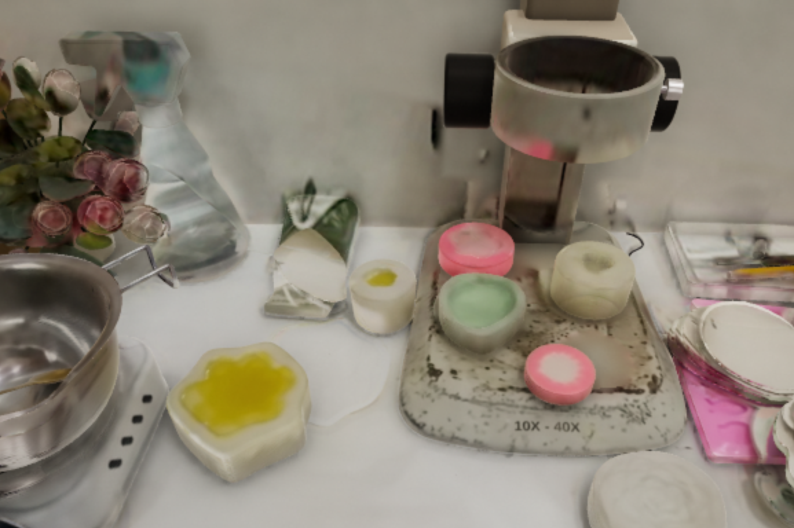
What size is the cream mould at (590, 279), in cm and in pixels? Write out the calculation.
Actual size ≈ 5.6 cm
Edge pixels: (553, 269), (630, 291)
Size in pixels = √((630 − 553)² + (291 − 269)²) = 80 px
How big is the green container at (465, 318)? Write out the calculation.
Actual size ≈ 5.9 cm
Edge pixels: (439, 314), (524, 314)
Size in pixels = 524 − 439 = 85 px
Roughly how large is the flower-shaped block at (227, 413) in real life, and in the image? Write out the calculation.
Actual size ≈ 8.5 cm
Edge pixels: (180, 437), (306, 374)
Size in pixels = √((306 − 180)² + (437 − 374)²) = 141 px
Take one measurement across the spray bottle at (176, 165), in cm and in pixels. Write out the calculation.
Actual size ≈ 18.7 cm
Edge pixels: (115, 31), (225, 274)
Size in pixels = √((225 − 115)² + (274 − 31)²) = 267 px
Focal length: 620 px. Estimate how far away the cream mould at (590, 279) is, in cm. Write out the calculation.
Distance from the camera = focal length × actual size ÷ size in pixels = 620 × 5.6 ÷ 80 = 43.4 cm
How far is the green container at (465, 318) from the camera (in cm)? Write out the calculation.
Distance from the camera = focal length × actual size ÷ size in pixels = 620 × 5.9 ÷ 85 = 43.0 cm
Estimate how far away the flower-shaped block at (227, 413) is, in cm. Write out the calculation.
Distance from the camera = focal length × actual size ÷ size in pixels = 620 × 8.5 ÷ 141 = 37.4 cm
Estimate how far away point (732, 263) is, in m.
0.527
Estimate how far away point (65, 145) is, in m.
0.429
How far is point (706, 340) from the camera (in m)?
0.420
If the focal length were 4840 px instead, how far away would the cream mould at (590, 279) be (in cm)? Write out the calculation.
Distance from the camera = focal length × actual size ÷ size in pixels = 4840 × 5.6 ÷ 80 = 338.8 cm
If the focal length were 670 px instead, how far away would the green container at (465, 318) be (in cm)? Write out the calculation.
Distance from the camera = focal length × actual size ÷ size in pixels = 670 × 5.9 ÷ 85 = 46.5 cm
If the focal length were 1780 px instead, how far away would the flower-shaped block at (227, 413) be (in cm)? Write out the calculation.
Distance from the camera = focal length × actual size ÷ size in pixels = 1780 × 8.5 ÷ 141 = 107.3 cm
